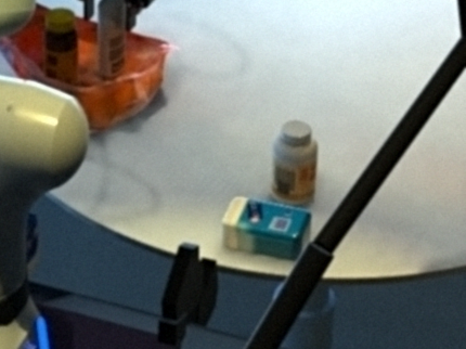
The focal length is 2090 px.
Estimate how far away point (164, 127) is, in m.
2.715
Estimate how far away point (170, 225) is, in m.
2.545
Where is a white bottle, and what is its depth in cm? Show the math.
Position in the image: (293, 171)
Opposite edges: (272, 169), (316, 170)
Span in pixels = sqrt((316 - 272)**2 + (170 - 169)**2) = 44 px
Physical span ~ 5.4 cm
Distance from the camera = focal length * physical span / span in pixels = 2090 * 5.4 / 44 = 256.5 cm
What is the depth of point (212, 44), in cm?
287.2
